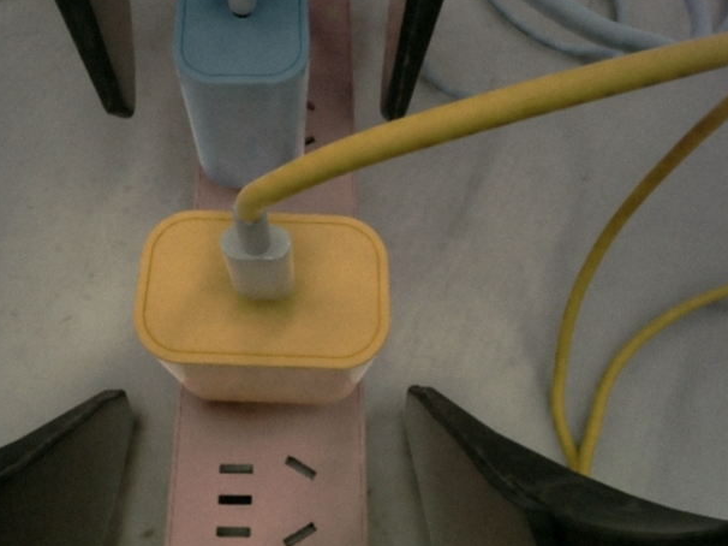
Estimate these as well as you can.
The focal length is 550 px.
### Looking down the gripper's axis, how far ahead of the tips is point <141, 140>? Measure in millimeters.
84 mm

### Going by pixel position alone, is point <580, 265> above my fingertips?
yes

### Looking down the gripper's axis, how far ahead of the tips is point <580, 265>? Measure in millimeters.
41 mm

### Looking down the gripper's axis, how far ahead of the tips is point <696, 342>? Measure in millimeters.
19 mm

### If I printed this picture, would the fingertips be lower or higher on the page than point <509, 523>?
higher

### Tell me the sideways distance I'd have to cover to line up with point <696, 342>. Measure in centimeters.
12.6 cm to the right

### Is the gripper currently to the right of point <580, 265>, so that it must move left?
no

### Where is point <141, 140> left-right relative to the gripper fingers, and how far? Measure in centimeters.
4.2 cm to the left

